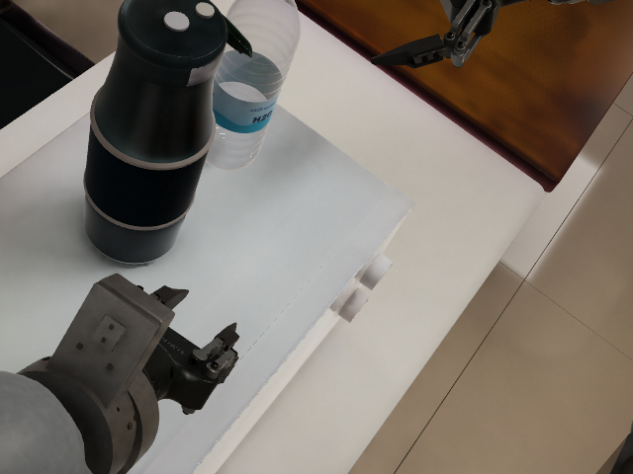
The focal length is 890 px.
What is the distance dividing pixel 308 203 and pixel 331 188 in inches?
1.38

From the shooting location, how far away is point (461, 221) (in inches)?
50.01

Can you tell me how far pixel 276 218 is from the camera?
84.9 centimetres

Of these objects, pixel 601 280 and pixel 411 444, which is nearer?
pixel 411 444

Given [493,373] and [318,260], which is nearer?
[318,260]

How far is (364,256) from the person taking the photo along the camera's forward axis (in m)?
0.854

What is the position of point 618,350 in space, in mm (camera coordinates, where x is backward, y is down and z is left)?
(-2181, 277, -739)

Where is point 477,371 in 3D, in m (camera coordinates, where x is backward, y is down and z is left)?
(-2.029, 0.308, -0.367)

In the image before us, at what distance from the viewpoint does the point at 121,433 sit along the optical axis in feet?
1.481

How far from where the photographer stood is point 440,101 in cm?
143.7

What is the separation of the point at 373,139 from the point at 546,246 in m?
1.128

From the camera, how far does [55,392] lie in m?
0.444

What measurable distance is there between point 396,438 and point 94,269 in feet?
4.056

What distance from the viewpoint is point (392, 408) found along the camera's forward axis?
1.073 m

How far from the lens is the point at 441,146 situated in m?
1.342

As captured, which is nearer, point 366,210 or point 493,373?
point 366,210

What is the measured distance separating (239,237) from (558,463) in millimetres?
1376

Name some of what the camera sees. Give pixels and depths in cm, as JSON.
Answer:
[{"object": "dark lidded water flask", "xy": [127, 207], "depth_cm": 69.7}]
